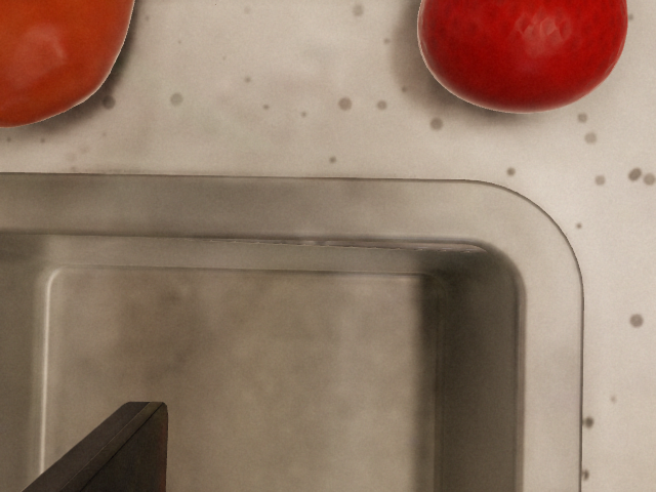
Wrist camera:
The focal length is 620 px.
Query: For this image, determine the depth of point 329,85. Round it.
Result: Roughly 15 cm.
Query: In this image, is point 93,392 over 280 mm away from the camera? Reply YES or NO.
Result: NO
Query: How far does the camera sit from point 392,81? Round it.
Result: Looks like 15 cm.
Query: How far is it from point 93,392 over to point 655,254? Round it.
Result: It comes to 18 cm.
